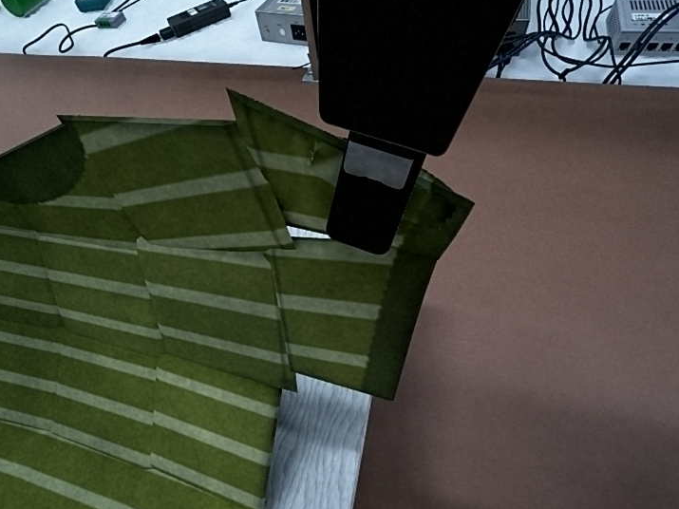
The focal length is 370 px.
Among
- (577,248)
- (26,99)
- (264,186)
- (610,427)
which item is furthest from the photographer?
(26,99)

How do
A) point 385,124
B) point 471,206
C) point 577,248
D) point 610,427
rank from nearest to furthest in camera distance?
point 385,124 → point 471,206 → point 610,427 → point 577,248

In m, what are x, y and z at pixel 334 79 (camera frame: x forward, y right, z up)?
(0.067, -0.001, 0.031)

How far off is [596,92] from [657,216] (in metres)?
0.220

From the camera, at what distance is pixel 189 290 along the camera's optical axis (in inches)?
7.14

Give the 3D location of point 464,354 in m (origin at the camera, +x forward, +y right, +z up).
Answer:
(0.349, 0.113, -0.093)

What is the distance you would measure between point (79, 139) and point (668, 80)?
28.41 inches

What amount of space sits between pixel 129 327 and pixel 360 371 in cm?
13.9

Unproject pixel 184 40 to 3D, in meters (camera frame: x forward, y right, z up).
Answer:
(0.792, -0.332, 0.453)

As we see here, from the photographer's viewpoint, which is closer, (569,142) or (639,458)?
(639,458)

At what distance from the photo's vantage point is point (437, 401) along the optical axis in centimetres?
32.7

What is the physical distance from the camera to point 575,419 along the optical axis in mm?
311

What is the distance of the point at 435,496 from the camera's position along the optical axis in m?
0.287

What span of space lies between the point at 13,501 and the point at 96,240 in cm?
17.1

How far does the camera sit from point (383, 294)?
0.480 feet

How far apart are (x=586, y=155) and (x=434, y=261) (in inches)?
17.64

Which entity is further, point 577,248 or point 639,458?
point 577,248

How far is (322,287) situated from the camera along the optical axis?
0.504 ft

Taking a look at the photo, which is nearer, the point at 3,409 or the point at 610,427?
the point at 3,409

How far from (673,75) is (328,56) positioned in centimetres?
71.8

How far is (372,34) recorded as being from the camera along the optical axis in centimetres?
5.7

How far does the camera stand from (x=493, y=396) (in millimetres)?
326

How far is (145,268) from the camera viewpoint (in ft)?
0.612
